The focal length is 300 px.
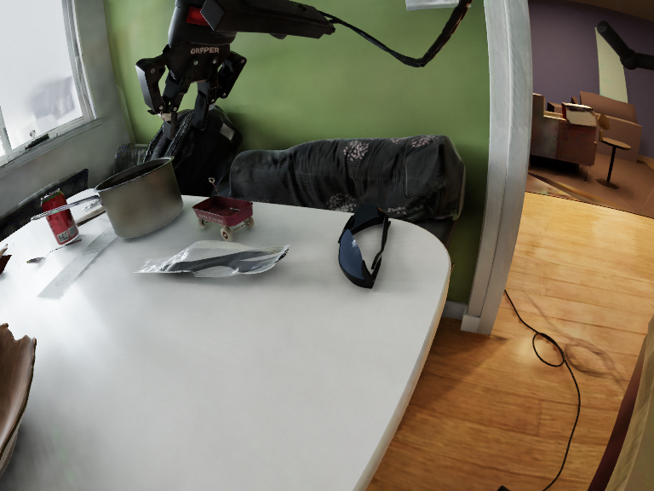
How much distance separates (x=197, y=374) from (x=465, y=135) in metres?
0.852

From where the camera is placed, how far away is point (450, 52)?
651 millimetres

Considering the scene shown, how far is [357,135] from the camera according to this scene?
94.4 cm

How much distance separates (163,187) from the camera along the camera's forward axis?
1.536 ft

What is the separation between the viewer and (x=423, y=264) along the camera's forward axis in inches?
11.88

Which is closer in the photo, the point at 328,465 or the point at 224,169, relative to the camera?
the point at 328,465

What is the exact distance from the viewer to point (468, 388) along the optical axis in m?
0.835

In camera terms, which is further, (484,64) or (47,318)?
(484,64)

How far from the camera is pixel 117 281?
1.140ft

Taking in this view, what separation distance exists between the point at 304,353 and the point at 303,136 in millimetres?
969

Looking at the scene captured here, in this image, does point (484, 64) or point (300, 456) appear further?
point (484, 64)

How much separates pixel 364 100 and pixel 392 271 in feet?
2.445

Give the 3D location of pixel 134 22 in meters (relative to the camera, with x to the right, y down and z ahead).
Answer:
(-1.160, -1.345, 1.185)

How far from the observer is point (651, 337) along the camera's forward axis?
145mm

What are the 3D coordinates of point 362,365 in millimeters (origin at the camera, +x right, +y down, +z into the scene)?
(26, 88, 208)

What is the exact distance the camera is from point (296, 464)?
14.7 centimetres

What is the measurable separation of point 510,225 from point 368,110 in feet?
1.845
